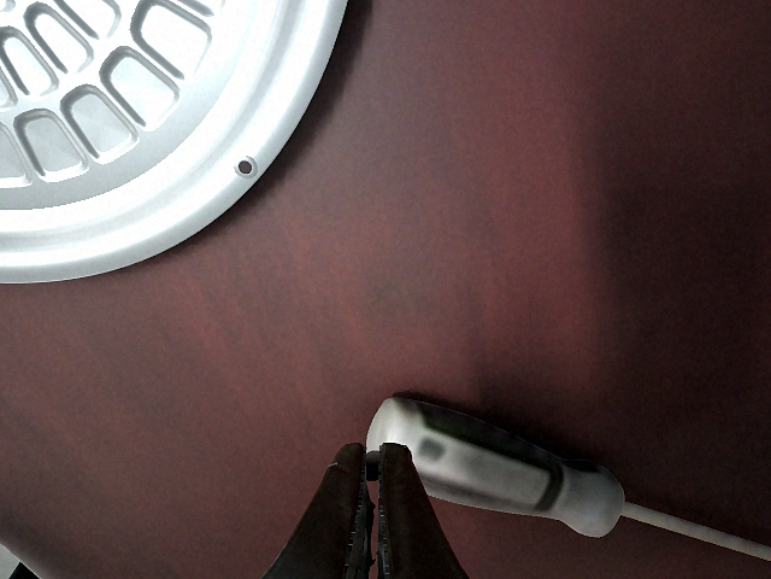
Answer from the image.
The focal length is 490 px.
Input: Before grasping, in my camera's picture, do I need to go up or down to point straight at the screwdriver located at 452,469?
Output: Down.
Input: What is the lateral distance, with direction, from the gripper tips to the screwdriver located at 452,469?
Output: 2.2 centimetres to the right.
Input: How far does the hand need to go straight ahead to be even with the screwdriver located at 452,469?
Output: 3.6 centimetres.
